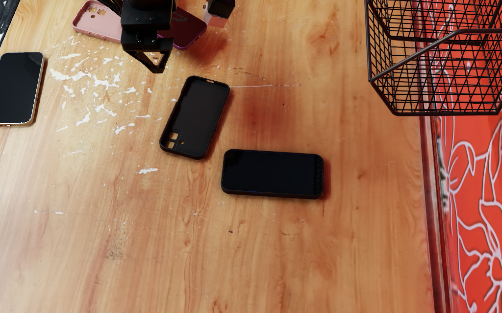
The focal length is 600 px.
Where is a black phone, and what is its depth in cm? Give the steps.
Pixel: (301, 180)
Endpoints: (224, 170), (322, 176)
Span in pixels = √((322 - 224)² + (176 - 170)²) = 98 px
Real span ≈ 14.6 cm
Distance from the camera = focal length × real span / span in pixels = 600 × 14.6 / 98 = 89.4 cm
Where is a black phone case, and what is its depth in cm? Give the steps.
Pixel: (201, 120)
Endpoints: (173, 108), (217, 126)
Span in pixels = √((217 - 173)² + (126 - 108)²) = 48 px
Real span ≈ 7.7 cm
Distance from the camera = focal length × real span / span in pixels = 600 × 7.7 / 48 = 96.2 cm
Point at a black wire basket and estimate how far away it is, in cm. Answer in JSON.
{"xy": [435, 43], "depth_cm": 54.9}
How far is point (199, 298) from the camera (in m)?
0.799
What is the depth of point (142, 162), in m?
0.913
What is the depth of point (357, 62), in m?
1.033
